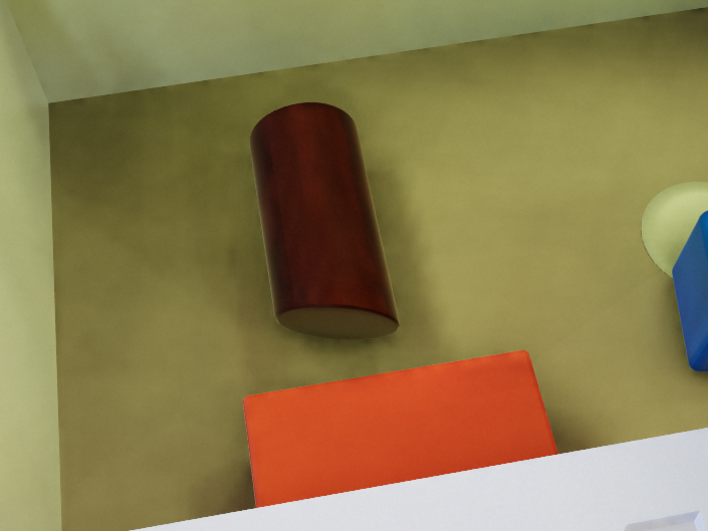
Where along the depth axis is the point at (41, 274), counting from the camera in millimeters?
=> 246 millimeters
Where along the depth axis is the point at (294, 64), counting from the camera in millimeters?
=> 294 millimeters
Where along the depth axis is the dark red cylinder at (299, 175), counting from the camera in millimeters?
=> 239 millimeters
Where along the depth axis is the point at (217, 302), counting from the camera in millimeters?
=> 254 millimeters
Where along the depth axis is the point at (318, 31), counting from the camera in millimeters?
=> 284 millimeters
